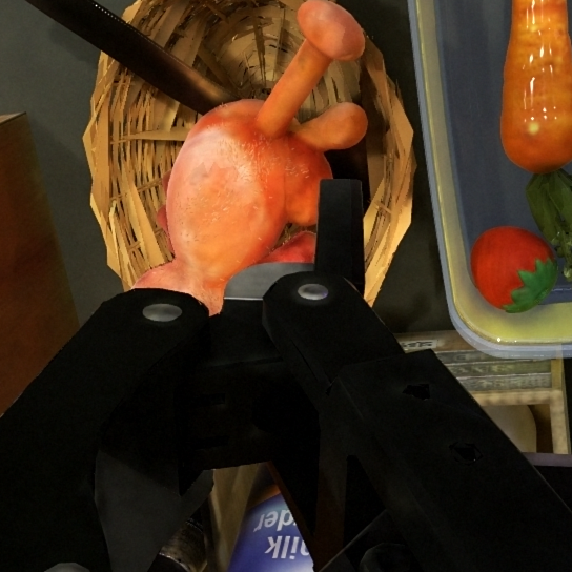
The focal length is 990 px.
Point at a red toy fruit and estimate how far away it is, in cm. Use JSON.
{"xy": [513, 274], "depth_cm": 51.0}
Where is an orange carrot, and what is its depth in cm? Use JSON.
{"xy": [548, 111], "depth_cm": 47.9}
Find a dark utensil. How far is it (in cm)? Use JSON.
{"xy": [151, 69], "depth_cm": 50.1}
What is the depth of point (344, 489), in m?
0.102
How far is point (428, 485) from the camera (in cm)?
8.4
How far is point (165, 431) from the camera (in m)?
0.113
